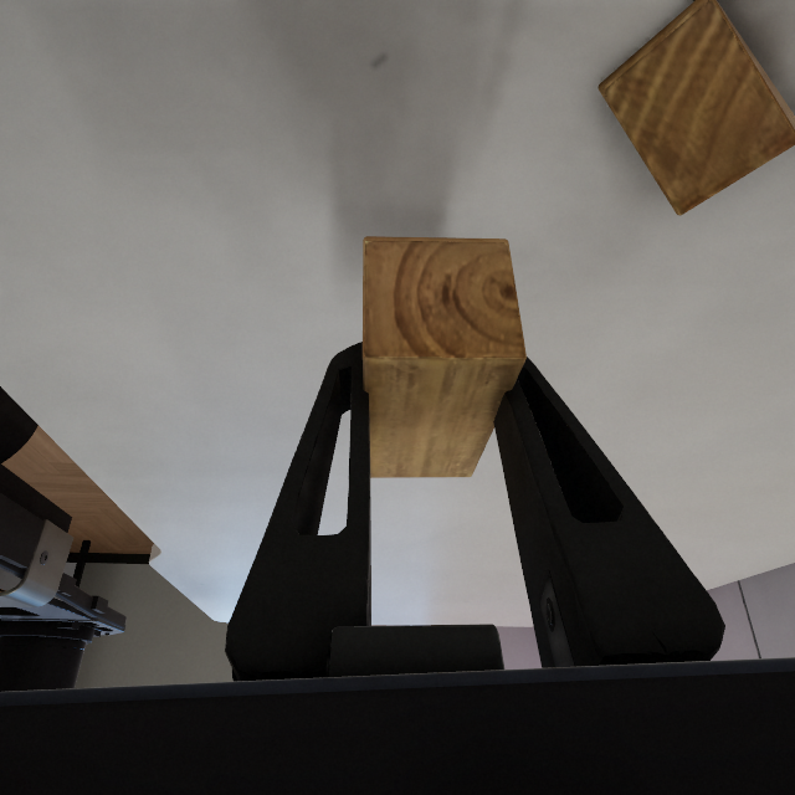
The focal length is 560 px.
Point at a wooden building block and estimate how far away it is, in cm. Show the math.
Location: (462, 342)
Opposite edges: (362, 357), (526, 357)
Span in pixels = 526 − 362 = 164 px
Physical span ≈ 2.9 cm
Distance = focal length × physical span / span in pixels = 560 × 2.9 / 164 = 9.9 cm
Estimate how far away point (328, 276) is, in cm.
17.7
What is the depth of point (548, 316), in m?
0.20
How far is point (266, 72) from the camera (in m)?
0.12
